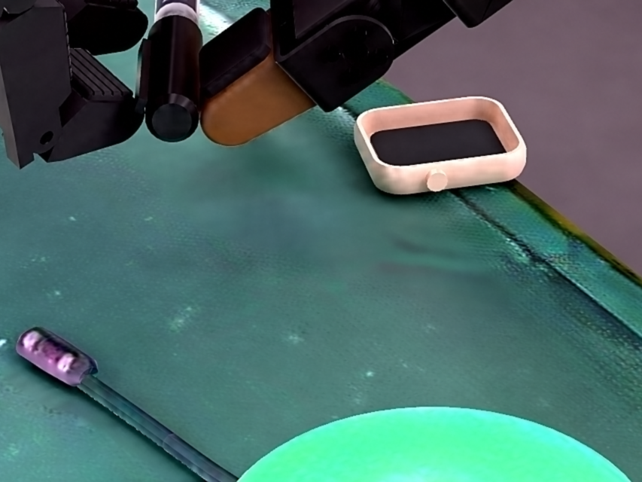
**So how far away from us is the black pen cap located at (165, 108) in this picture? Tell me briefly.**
It's 57.8 cm away.

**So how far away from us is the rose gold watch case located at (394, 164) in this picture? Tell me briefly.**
It's 65.5 cm away.

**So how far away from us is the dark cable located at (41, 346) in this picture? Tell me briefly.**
It's 57.7 cm away.

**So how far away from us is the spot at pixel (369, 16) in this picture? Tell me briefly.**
It's 56.5 cm away.

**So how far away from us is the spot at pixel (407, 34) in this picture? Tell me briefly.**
It's 56.9 cm away.

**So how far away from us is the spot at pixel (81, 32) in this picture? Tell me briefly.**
It's 60.3 cm away.

